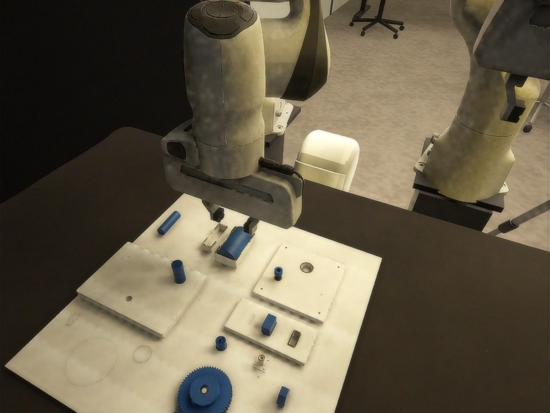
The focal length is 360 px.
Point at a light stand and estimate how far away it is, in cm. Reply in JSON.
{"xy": [533, 213], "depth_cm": 98.1}
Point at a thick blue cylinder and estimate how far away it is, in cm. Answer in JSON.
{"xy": [241, 237], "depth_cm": 57.0}
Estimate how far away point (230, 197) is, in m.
0.485
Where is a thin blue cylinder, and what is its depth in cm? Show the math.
Position in the image: (173, 219)
Edges: (159, 233), (178, 212)
Size in the image = √((178 − 159)² + (233 − 212)²) = 28 px
Actual size ≈ 5.1 cm
Distance = focal length × actual size ÷ size in the image = 360 × 5.1 ÷ 28 = 65.6 cm
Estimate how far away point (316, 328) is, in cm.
49.2
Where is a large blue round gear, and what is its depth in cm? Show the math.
Position in the image: (189, 404)
Edges: (179, 389), (231, 389)
Size in the image = 231 − 179 = 52 px
Actual size ≈ 6.1 cm
Distance = focal length × actual size ÷ size in the image = 360 × 6.1 ÷ 52 = 42.2 cm
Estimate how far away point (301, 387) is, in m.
0.433
